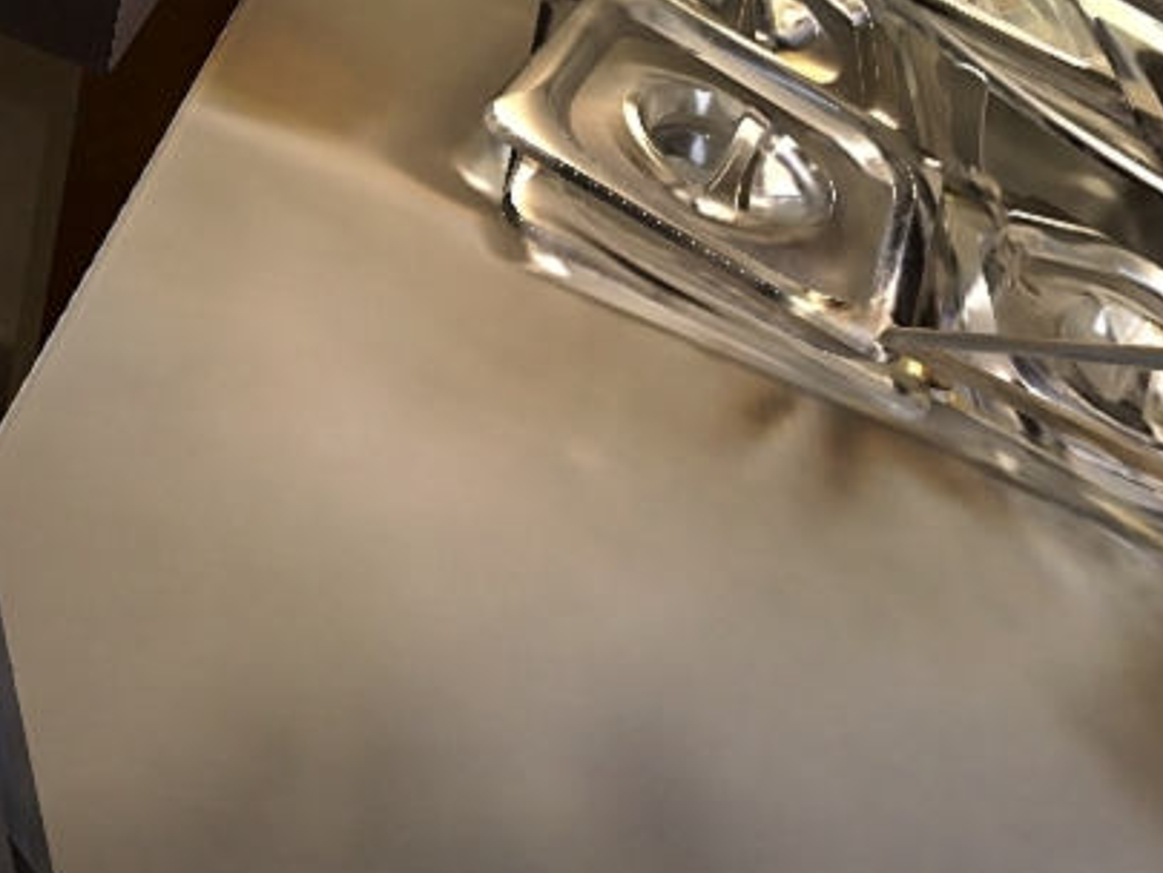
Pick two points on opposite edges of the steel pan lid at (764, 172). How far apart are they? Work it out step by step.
True span ≈ 15.3 cm
Endpoints: (543, 40), (924, 268)
Apparent span = √((924 − 543)² + (268 − 40)²) = 444 px
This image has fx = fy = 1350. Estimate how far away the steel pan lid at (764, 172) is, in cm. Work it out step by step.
Depth = focal length × true span ÷ apparent span = 1350 × 15.3 ÷ 444 = 46.5 cm
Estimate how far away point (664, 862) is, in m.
0.28
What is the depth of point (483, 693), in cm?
29.2
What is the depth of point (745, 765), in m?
0.31
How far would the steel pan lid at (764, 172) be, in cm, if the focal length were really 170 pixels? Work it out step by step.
Depth = focal length × true span ÷ apparent span = 170 × 15.3 ÷ 444 = 5.9 cm
